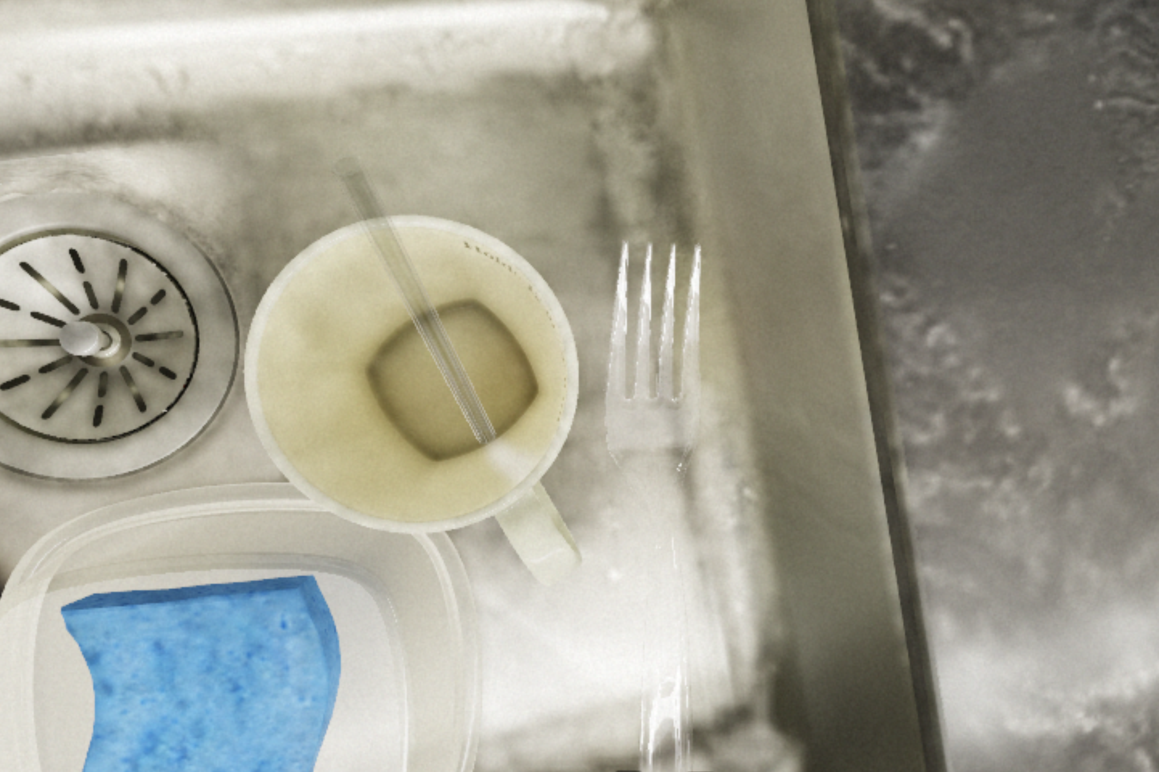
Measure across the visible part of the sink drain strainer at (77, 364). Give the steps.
Actual size ≈ 8.3 cm
Edge pixels: (77, 234), (77, 440)
Apparent size = 440 − 234 = 206 px
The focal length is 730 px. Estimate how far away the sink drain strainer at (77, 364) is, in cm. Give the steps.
Distance from the camera = focal length × actual size / apparent size = 730 × 8.3 / 206 = 29.4 cm
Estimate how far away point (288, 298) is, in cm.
21.1
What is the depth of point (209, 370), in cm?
30.3
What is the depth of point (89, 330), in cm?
29.3
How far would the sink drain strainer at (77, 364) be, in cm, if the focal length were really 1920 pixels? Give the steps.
Distance from the camera = focal length × actual size / apparent size = 1920 × 8.3 / 206 = 77.4 cm
